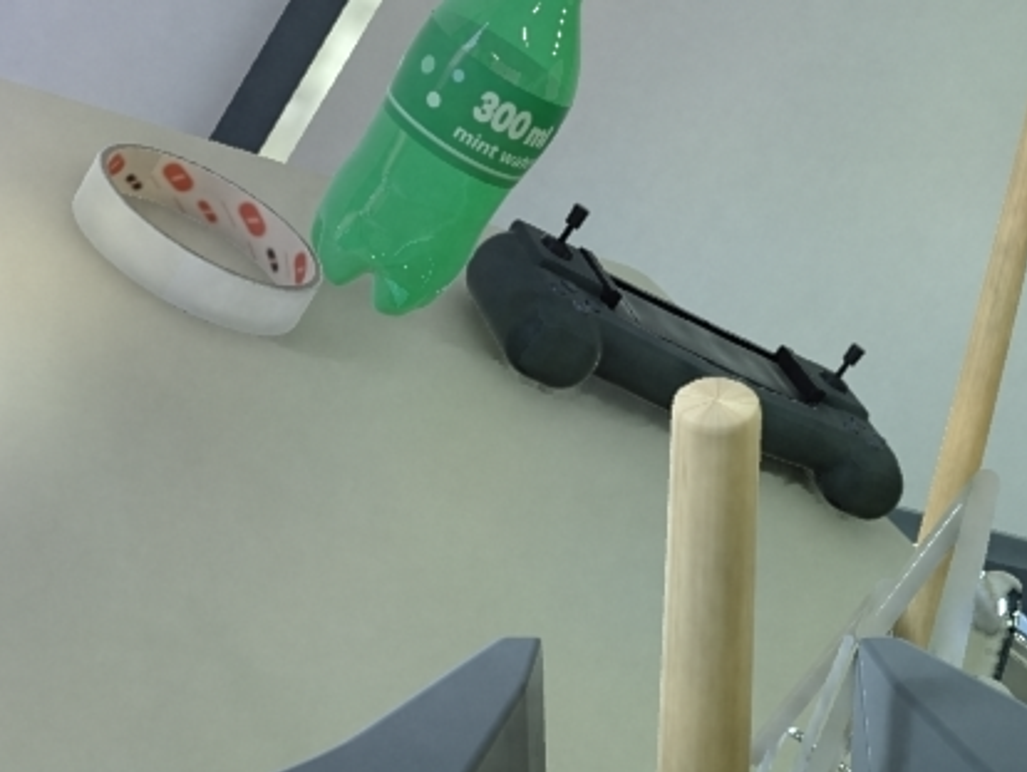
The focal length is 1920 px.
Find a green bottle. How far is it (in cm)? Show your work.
Pixel: (452, 105)
Edge pixels: (383, 99), (520, 180)
Span in pixels = √((520 − 383)² + (180 − 99)²) = 159 px
Real span ≈ 5.7 cm
Depth = focal length × real span ÷ span in pixels = 1920 × 5.7 ÷ 159 = 68.8 cm
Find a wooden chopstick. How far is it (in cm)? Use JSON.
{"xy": [698, 634], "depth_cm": 9.4}
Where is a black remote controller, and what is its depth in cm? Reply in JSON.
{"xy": [559, 338], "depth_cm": 73.5}
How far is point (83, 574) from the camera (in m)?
0.460
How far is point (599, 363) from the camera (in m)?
0.762
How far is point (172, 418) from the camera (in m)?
0.552
